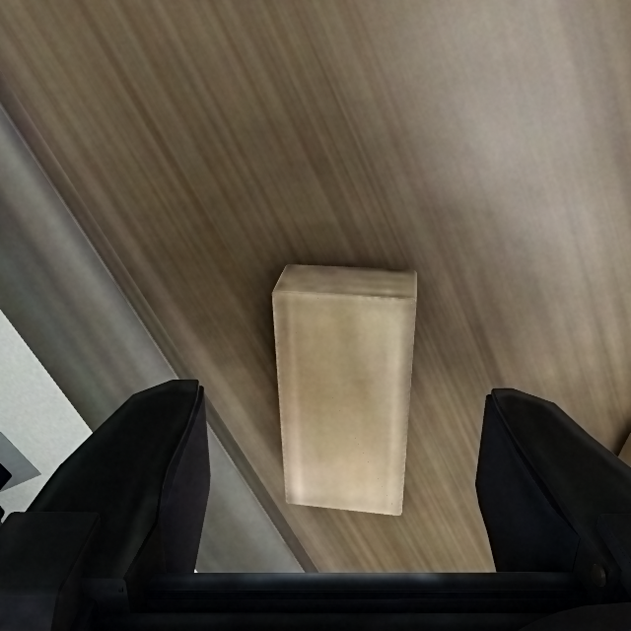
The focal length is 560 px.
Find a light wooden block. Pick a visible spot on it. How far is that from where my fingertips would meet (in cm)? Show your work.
Where the fingertips would meet: at (341, 433), depth ≈ 10.8 cm
Light wooden block: at (331, 422), depth ≈ 12.8 cm
Ahead = object depth − fingertip depth = 12.8 − 10.8 = 2.0 cm
Right of the fingertips ≈ -0.1 cm
Down from the fingertips ≈ 0.2 cm
Distance = √(ahead² + right² + down²) = √(2.0² + (-0.1)² + 0.2²) = 2.0 cm
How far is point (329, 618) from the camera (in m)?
0.065
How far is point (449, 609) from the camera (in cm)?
7.0
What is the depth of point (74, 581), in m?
0.062
